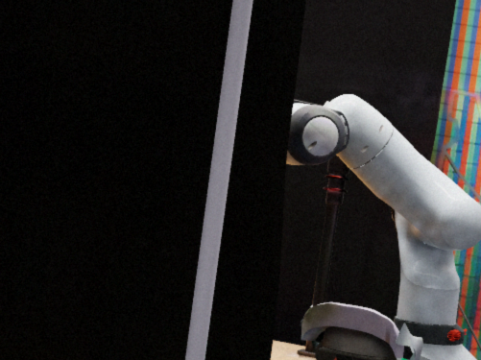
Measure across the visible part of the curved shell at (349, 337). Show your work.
Actual span ~ 22.3 cm
Edges: (301, 328), (421, 352)
Span in the image = sqrt((421 - 301)**2 + (352 - 328)**2) = 122 px
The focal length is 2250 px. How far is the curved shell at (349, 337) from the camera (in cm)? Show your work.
Depth = focal length * actual span / span in the image = 2250 * 22.3 / 122 = 411.3 cm
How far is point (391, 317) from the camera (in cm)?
492.2
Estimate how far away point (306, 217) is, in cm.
491.5
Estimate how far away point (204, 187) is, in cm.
354.2
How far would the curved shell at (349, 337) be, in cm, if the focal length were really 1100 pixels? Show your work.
Depth = focal length * actual span / span in the image = 1100 * 22.3 / 122 = 201.1 cm
